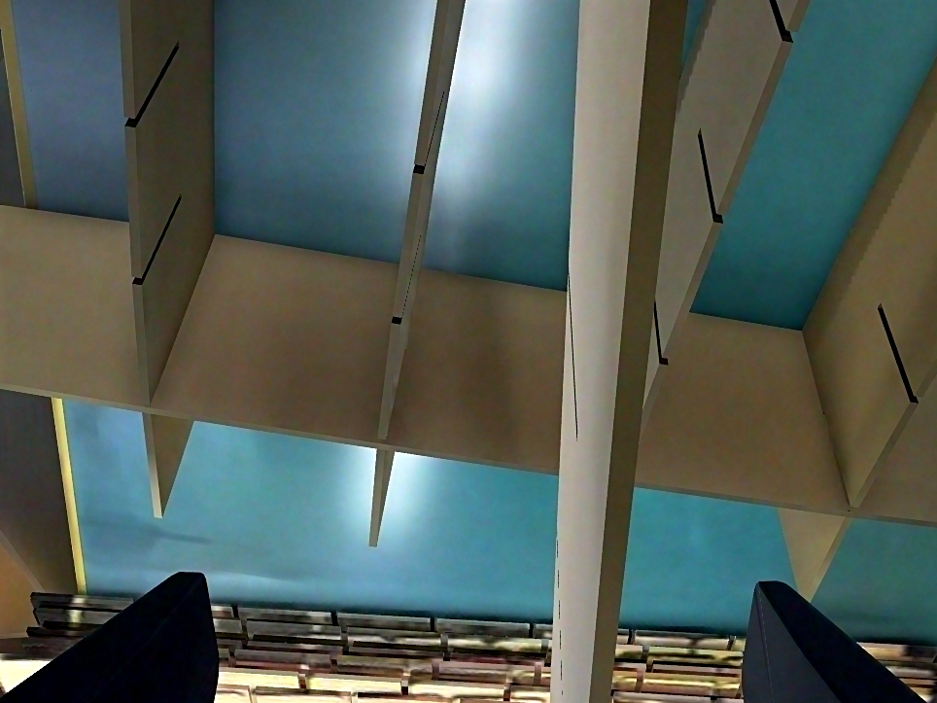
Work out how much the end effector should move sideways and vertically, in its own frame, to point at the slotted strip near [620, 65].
14 mm to the right / 53 mm up

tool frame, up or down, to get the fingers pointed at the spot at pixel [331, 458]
Down

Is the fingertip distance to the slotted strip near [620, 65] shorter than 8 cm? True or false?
True

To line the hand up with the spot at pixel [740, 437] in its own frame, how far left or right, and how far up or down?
90 mm to the right / 148 mm down

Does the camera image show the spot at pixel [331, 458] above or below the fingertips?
Above

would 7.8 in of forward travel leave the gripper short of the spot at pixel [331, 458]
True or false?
True

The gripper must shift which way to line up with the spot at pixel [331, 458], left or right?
Left

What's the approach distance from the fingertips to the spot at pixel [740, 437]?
259 mm

